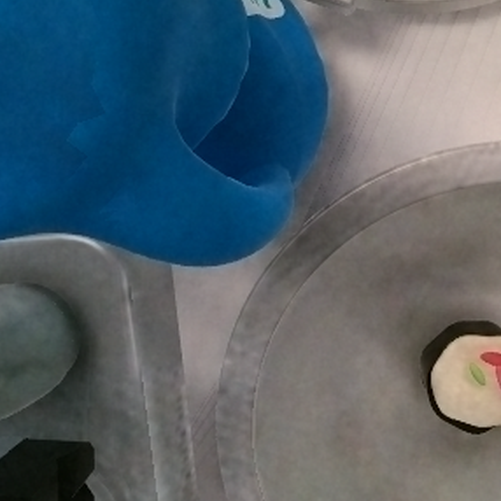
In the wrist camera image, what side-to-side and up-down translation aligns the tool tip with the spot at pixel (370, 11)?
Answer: right 0.010 m, up 0.092 m
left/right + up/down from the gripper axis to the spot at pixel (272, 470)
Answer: left 0.017 m, down 0.035 m
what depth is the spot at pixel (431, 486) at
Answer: 0.184 m
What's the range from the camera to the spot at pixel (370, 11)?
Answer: 0.125 m
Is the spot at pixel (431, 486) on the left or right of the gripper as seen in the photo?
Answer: right
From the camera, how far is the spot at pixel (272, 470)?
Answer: 0.150 m
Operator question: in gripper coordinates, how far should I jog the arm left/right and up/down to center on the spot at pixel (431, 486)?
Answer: right 0.037 m, down 0.061 m
